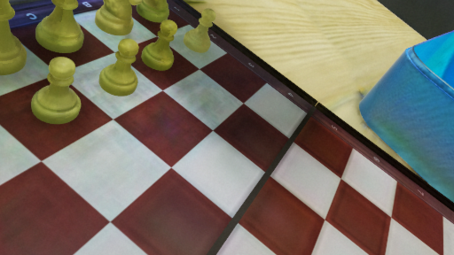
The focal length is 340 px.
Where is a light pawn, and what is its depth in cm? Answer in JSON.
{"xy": [199, 42], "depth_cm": 16.0}
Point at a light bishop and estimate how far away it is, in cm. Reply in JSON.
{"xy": [60, 25], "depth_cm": 11.9}
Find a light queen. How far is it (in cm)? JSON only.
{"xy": [0, 53], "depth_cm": 10.2}
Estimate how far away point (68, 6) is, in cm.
11.5
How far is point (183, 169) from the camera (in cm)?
11.2
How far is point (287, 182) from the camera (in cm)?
12.9
